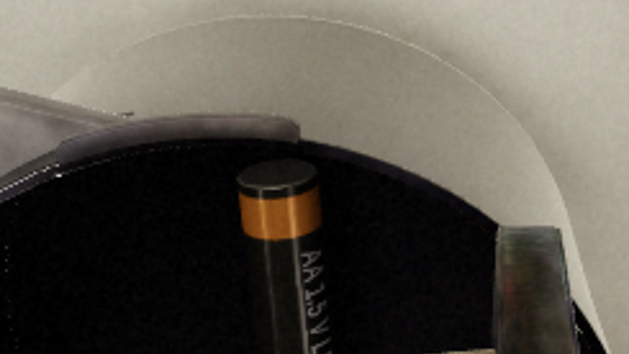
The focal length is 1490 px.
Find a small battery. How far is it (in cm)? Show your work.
Location: (286, 239)
Edge pixels: (252, 292), (328, 283)
Span in pixels = sqrt((328 - 252)**2 + (292 - 283)**2) = 77 px
Physical span ~ 1.4 cm
Depth = focal length * physical span / span in pixels = 1490 * 1.4 / 77 = 27.1 cm
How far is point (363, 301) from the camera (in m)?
0.283
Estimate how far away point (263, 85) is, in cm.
21.2
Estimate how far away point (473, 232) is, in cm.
27.7
